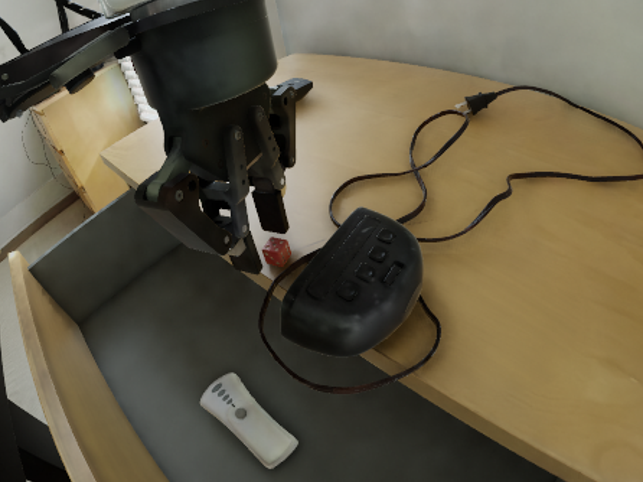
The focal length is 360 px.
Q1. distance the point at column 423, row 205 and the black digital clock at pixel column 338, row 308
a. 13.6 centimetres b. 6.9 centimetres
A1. a. 13.6 centimetres

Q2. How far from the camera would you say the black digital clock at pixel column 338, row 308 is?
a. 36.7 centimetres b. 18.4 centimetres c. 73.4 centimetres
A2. b. 18.4 centimetres

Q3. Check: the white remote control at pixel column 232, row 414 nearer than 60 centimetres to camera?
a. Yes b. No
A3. a. Yes

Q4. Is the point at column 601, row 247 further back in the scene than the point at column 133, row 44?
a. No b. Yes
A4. b. Yes

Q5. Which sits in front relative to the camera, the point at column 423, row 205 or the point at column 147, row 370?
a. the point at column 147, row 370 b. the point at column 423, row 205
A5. b. the point at column 423, row 205

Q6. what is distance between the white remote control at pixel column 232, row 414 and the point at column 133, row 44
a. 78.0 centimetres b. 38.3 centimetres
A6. b. 38.3 centimetres

